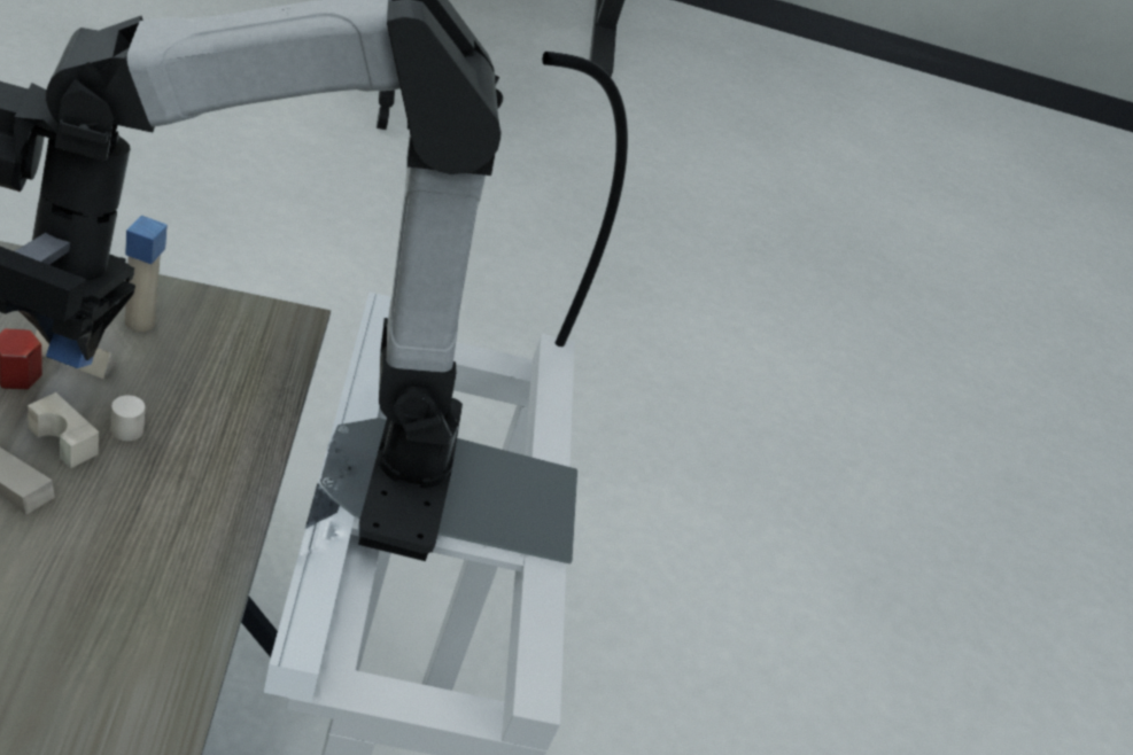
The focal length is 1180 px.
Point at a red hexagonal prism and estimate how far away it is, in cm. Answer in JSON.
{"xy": [7, 365], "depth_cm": 105.8}
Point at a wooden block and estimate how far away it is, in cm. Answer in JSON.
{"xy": [44, 418], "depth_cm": 103.0}
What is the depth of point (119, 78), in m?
0.798
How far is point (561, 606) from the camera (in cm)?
105.2
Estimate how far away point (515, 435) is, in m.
1.394
